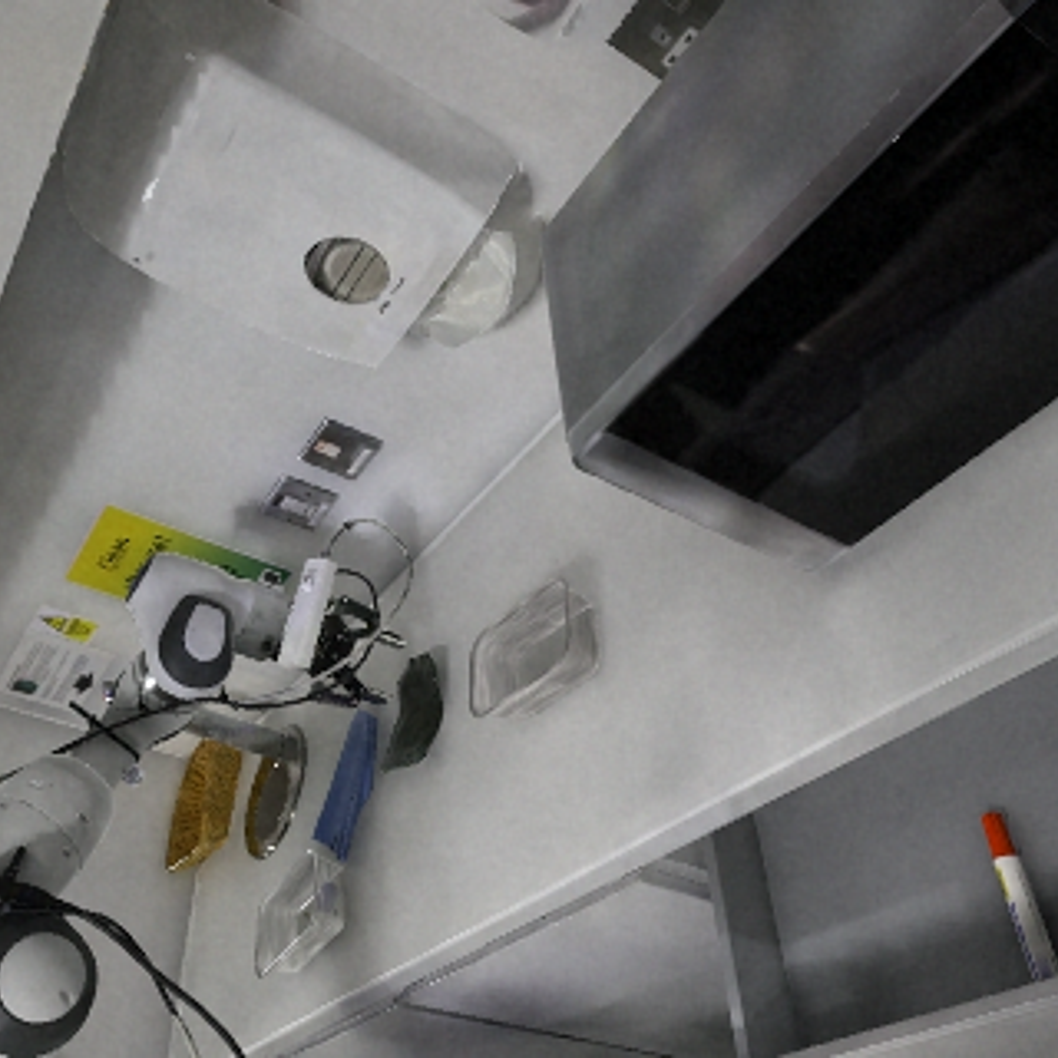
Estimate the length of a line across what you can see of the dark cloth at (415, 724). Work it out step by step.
Physical size ≈ 14.1 cm
Edge pixels: (407, 766), (429, 655)
Size in pixels = sqrt((429 - 407)^2 + (766 - 655)^2) = 113 px
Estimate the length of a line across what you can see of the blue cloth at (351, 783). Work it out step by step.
Physical size ≈ 19.0 cm
Edge pixels: (330, 847), (374, 717)
Size in pixels = sqrt((374 - 330)^2 + (847 - 717)^2) = 137 px
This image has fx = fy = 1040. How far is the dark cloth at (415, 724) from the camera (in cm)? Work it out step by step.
Distance from the camera = focal length * physical size / size in pixels = 1040 * 14.1 / 113 = 129.8 cm
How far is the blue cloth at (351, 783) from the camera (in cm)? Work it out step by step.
Distance from the camera = focal length * physical size / size in pixels = 1040 * 19.0 / 137 = 144.2 cm
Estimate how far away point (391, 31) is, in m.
0.946
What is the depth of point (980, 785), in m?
0.856
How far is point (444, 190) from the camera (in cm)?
93.7
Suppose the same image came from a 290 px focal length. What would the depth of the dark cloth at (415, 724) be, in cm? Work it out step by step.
Distance from the camera = focal length * physical size / size in pixels = 290 * 14.1 / 113 = 36.2 cm
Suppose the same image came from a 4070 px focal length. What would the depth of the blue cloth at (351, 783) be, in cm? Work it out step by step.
Distance from the camera = focal length * physical size / size in pixels = 4070 * 19.0 / 137 = 564.5 cm
